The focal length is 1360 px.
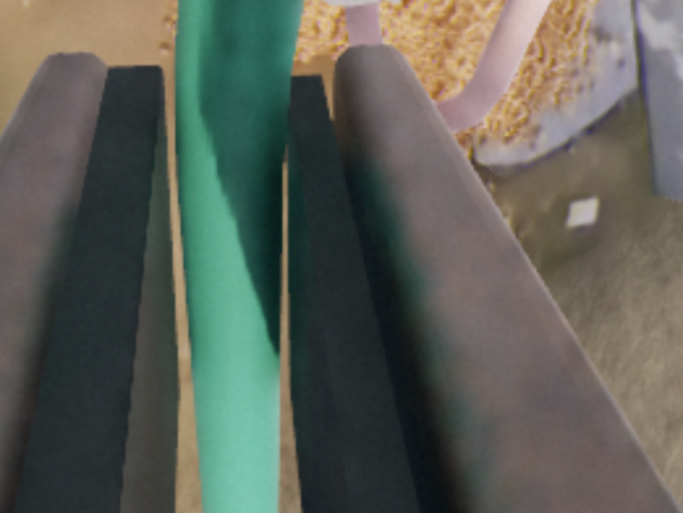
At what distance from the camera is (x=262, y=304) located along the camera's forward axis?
7.5cm

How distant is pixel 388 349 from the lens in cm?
5.3

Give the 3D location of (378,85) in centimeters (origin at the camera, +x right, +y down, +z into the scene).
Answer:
(0.2, -0.9, 6.9)

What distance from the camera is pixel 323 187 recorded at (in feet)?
0.20

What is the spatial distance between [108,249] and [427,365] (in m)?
0.01

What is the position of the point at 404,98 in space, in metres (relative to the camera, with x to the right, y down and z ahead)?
(0.003, -0.008, 0.067)

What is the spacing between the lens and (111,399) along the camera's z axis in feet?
0.14

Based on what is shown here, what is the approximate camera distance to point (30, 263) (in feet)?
0.17

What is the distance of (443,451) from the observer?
0.138 feet

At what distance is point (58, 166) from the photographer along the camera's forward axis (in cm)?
6.0

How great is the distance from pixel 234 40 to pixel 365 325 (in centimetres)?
1.4

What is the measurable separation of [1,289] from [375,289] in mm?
16

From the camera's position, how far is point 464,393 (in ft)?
0.14

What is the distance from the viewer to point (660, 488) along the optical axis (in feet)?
0.13

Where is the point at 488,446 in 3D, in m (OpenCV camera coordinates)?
(0.004, 0.006, 0.041)
